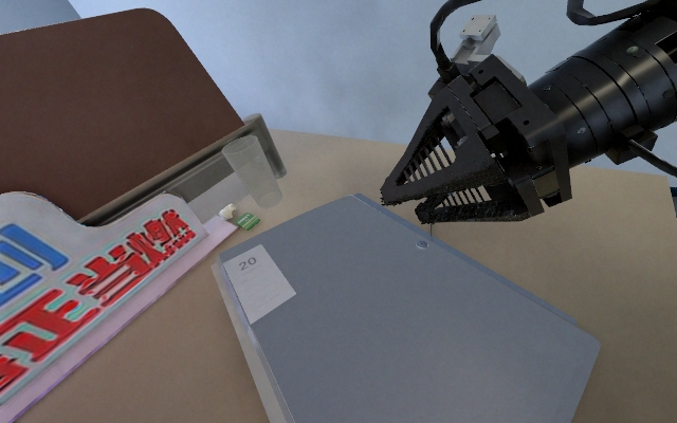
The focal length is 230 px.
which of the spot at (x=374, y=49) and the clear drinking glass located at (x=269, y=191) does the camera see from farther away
spot at (x=374, y=49)
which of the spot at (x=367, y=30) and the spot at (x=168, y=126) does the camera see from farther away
spot at (x=367, y=30)
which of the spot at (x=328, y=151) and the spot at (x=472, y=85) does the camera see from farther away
spot at (x=328, y=151)
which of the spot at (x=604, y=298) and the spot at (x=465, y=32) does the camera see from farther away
spot at (x=604, y=298)
